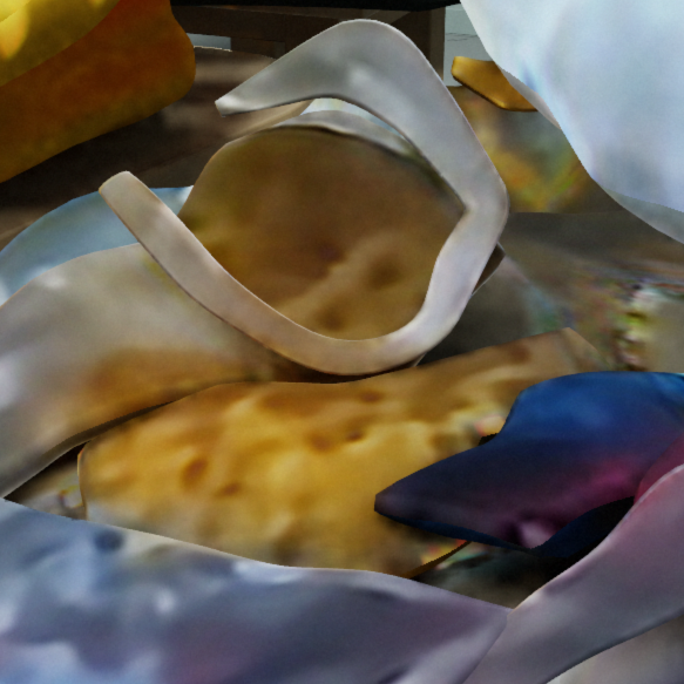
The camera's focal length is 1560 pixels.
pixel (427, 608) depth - 0.273 m
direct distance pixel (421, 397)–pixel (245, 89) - 0.110 m
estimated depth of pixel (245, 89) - 0.423 m
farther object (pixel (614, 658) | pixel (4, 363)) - pixel (4, 363)
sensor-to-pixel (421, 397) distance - 0.364 m
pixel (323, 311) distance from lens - 0.401 m
